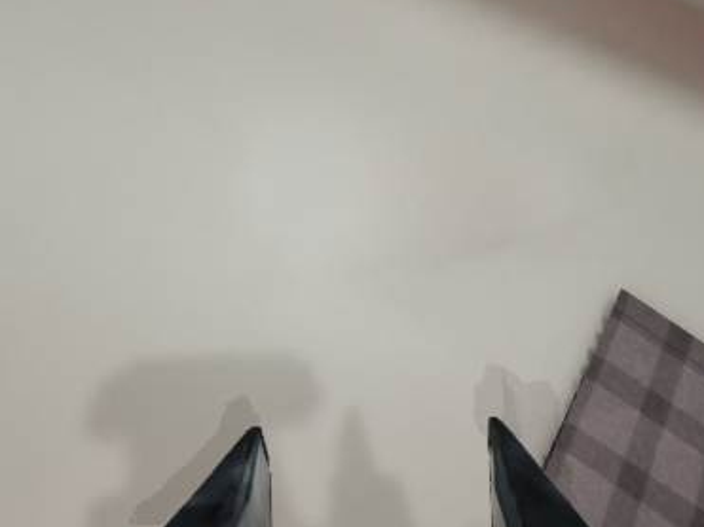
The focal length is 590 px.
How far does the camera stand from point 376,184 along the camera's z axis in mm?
308

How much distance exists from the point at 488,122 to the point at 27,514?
28.8 centimetres

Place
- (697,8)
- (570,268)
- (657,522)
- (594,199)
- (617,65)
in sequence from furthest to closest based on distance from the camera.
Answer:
1. (697,8)
2. (617,65)
3. (594,199)
4. (570,268)
5. (657,522)

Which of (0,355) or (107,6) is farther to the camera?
(107,6)

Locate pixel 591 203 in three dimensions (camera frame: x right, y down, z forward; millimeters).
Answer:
(138, -34, 334)

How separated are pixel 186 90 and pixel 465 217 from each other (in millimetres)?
156

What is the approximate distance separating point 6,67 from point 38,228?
0.085m

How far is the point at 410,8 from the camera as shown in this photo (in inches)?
14.32

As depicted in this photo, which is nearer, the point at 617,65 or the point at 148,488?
the point at 148,488

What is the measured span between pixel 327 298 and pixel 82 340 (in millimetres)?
103

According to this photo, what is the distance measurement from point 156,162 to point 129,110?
30 mm

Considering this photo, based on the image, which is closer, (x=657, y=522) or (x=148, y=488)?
(x=148, y=488)

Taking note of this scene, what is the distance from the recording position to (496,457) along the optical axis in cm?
9.4

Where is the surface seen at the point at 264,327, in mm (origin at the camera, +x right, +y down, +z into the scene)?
(-38, 29, 266)

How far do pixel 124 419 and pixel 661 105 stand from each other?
36.4 centimetres

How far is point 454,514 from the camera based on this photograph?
25.0 cm

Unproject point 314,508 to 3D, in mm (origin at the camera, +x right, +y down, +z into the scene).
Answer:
(-15, 100, 240)

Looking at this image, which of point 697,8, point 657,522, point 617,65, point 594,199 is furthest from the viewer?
point 697,8

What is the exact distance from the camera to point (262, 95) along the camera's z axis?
0.315 meters

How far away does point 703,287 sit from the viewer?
1.074 feet

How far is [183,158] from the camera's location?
11.47 inches

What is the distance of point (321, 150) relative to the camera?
31.0 cm

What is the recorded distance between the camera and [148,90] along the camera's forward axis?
303mm
